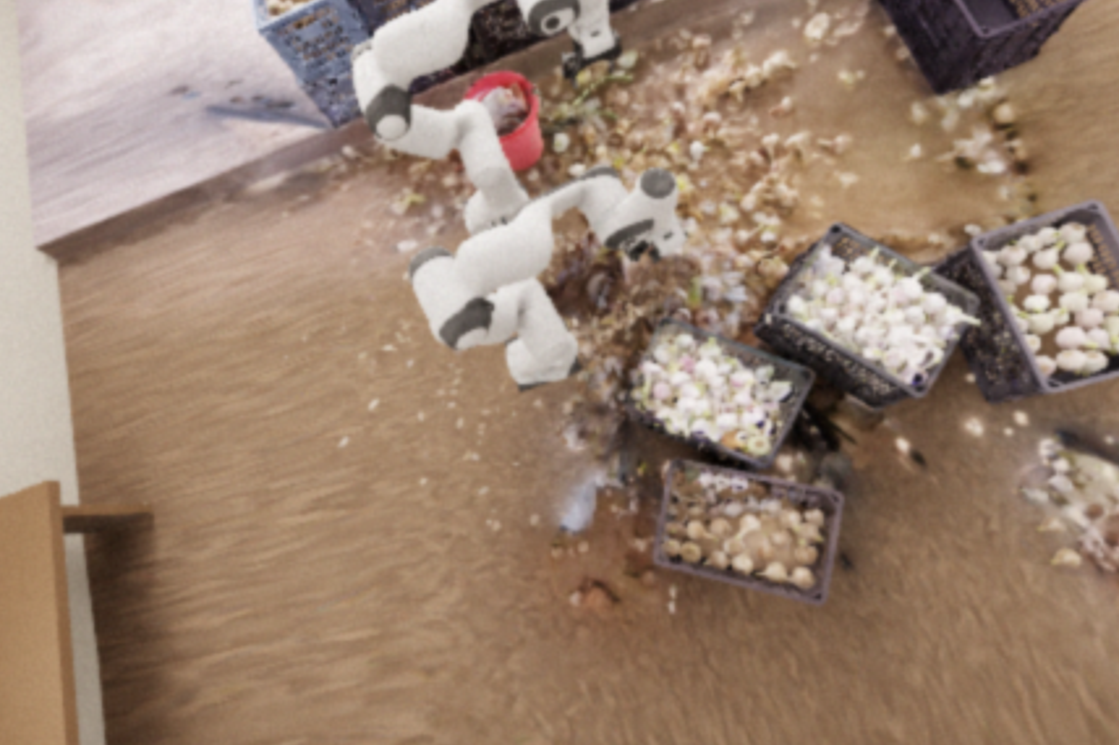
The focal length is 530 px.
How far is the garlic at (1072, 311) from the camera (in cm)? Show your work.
Actual span ≈ 36.6 cm
Endpoints: (1034, 235), (1100, 368)
Span in pixels = √((1100 - 1034)² + (368 - 235)²) = 148 px
Depth = focal length × actual span / span in pixels = 530 × 36.6 / 148 = 131.1 cm
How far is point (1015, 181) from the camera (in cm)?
156.3
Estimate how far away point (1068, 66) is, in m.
1.591
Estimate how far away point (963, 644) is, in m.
1.435
